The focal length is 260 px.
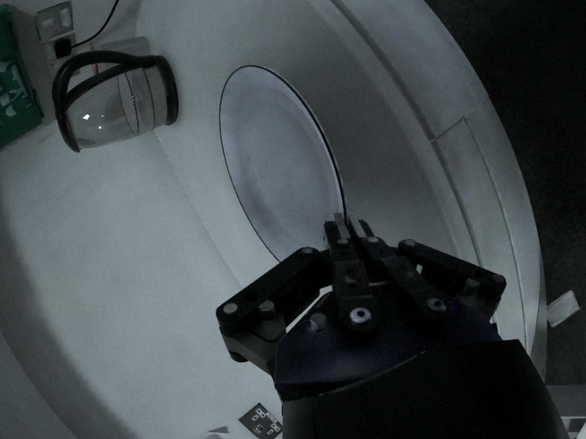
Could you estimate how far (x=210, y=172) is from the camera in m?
0.473

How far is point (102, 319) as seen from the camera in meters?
0.462

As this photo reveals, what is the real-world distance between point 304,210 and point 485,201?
0.246 metres

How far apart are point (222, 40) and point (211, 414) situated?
0.806 meters

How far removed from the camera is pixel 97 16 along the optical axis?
1.075 ft

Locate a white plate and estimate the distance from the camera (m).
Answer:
[274,153], 0.217 m

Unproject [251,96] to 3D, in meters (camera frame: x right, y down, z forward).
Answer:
(-0.035, -0.106, 0.203)

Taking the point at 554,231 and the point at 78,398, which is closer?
the point at 78,398

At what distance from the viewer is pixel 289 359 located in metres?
0.066

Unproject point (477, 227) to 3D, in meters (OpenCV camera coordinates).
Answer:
(0.201, 0.007, 0.232)

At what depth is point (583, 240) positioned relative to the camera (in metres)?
0.551

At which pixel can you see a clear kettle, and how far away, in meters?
(135, 81), 0.361 meters

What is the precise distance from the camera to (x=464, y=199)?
22.5 centimetres

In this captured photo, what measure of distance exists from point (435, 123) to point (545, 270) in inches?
44.74

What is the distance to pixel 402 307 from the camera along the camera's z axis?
0.081 m

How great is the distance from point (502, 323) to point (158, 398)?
729 mm

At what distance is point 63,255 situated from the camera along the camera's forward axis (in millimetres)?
442

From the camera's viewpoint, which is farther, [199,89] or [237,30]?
[199,89]

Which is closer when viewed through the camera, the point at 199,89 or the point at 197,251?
the point at 199,89
